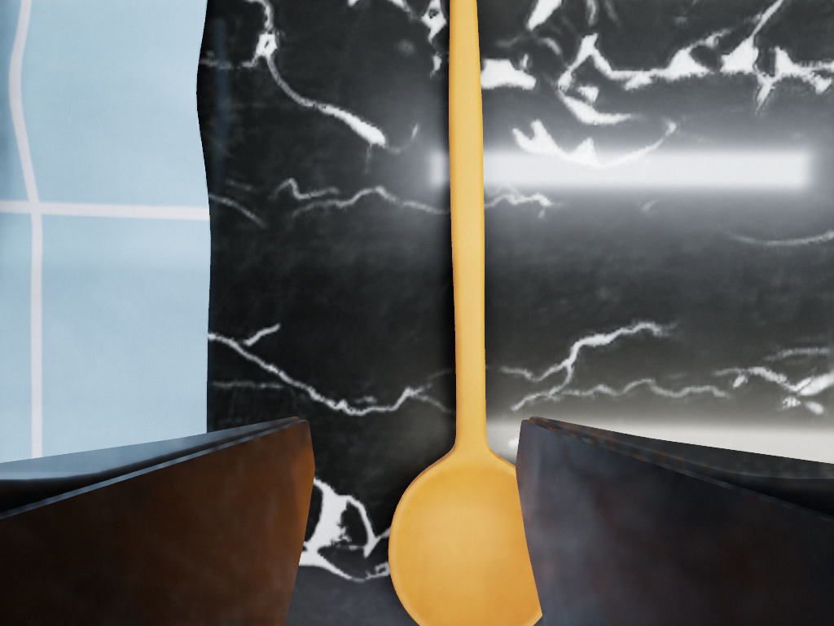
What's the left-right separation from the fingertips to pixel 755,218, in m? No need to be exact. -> Right: 0.08 metres.
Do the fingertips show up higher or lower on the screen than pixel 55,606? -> Higher.
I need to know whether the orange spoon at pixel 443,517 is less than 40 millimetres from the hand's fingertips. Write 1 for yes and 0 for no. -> 0
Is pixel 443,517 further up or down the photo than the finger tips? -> Down.
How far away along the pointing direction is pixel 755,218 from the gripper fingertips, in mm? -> 76 millimetres.
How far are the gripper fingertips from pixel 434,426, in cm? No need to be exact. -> 7 centimetres.
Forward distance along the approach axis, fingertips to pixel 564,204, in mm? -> 80 millimetres.
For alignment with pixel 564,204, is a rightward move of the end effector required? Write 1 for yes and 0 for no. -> 1
